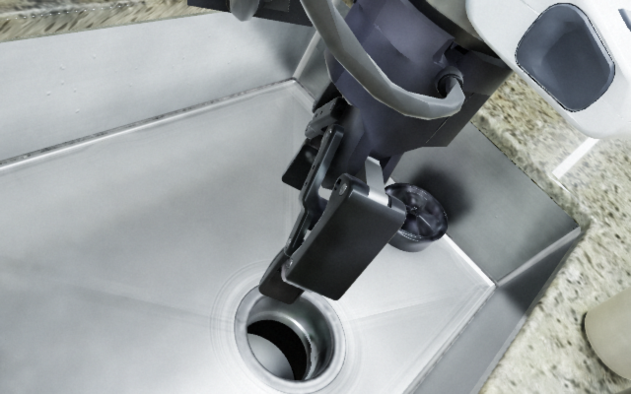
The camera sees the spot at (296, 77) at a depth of 71.8 centimeters.
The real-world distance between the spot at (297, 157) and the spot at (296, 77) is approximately 41.1 centimeters.
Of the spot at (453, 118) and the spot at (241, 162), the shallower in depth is the spot at (453, 118).
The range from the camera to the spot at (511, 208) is 58.6 centimeters.
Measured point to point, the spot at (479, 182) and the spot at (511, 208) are 4.5 centimeters apart.
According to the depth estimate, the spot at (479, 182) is 59.9 centimeters from the camera.
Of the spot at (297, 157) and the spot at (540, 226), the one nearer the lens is the spot at (297, 157).
